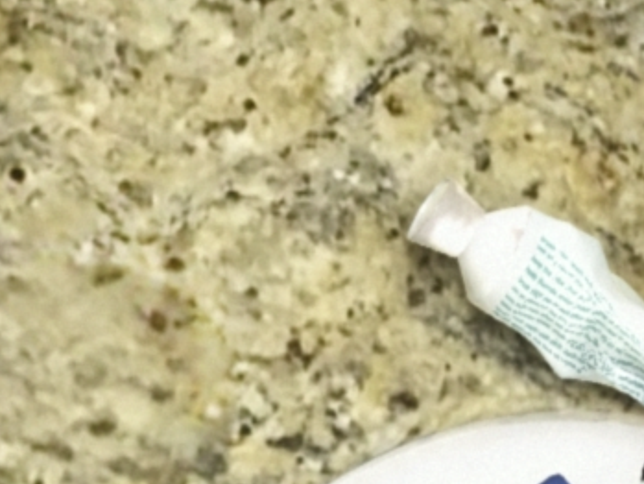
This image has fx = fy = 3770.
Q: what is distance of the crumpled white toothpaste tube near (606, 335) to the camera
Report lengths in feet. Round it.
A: 4
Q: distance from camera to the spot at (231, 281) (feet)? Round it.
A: 4
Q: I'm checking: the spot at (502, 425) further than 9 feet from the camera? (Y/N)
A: N.
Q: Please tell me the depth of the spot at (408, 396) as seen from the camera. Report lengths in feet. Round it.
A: 4
